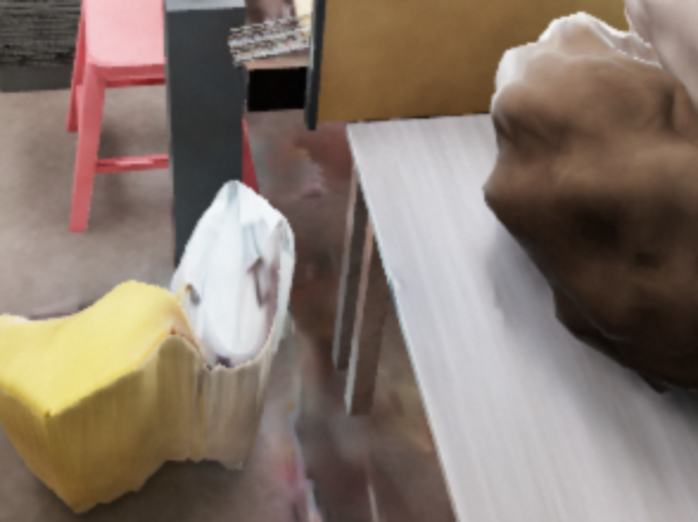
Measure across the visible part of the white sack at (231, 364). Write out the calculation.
True span ≈ 55.6 cm
Endpoints: (231, 180), (231, 469)
Apparent span = 469 - 180 = 289 px
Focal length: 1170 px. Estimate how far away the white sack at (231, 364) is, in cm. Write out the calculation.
Depth = focal length · true span / apparent span = 1170 · 55.6 / 289 = 225.1 cm
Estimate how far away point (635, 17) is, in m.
1.59
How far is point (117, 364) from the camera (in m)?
1.90
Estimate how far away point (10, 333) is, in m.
2.05
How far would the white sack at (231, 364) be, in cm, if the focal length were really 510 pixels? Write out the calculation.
Depth = focal length · true span / apparent span = 510 · 55.6 / 289 = 98.1 cm
